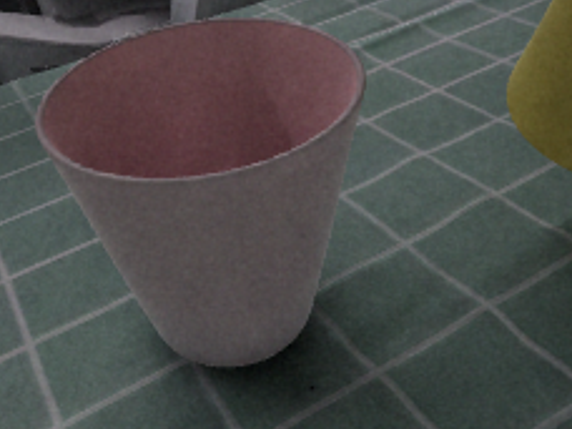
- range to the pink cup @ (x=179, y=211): 9.5 cm.
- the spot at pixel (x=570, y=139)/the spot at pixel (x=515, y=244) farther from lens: The spot at pixel (x=515, y=244).
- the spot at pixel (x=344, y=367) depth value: 15.2 cm.
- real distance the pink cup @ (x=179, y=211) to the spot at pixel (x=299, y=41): 6.8 cm.
